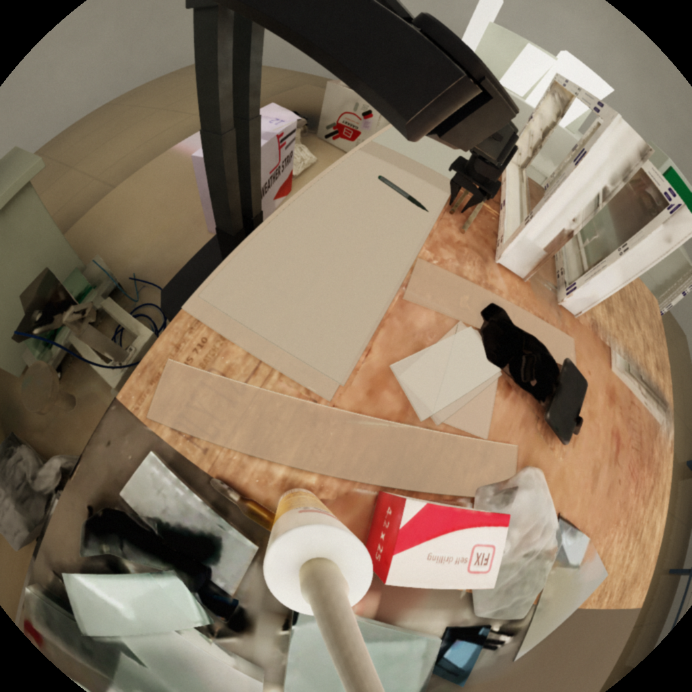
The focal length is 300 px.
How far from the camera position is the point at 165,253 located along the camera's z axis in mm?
1407

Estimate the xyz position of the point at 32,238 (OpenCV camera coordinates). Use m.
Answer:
(-1.412, -0.482, 0.735)

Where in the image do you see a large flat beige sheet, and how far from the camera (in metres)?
(311, 308), 0.392 metres

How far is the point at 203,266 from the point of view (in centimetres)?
115.0

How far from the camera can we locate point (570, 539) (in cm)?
32.3

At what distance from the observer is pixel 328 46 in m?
0.159

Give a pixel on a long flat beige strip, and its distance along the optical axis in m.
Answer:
(297, 426), 0.334 m

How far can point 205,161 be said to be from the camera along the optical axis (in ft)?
1.935

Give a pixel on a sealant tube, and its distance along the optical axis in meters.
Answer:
(296, 519), 0.126 meters

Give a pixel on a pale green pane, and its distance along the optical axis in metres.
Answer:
[142,615], 0.176 metres

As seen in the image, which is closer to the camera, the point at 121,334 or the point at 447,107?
the point at 447,107

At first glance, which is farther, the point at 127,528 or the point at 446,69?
the point at 127,528

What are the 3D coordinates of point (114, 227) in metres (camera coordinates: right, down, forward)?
(-1.500, -0.769, 1.414)

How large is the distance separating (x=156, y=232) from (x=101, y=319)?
0.635m

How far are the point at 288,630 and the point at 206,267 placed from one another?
49.40 inches

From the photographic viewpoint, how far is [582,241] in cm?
53.1

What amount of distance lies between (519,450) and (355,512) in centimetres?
26.0

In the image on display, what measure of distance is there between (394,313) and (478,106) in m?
0.295

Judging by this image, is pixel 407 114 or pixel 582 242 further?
pixel 582 242

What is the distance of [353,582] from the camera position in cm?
10.0

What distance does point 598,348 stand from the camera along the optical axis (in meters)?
0.504
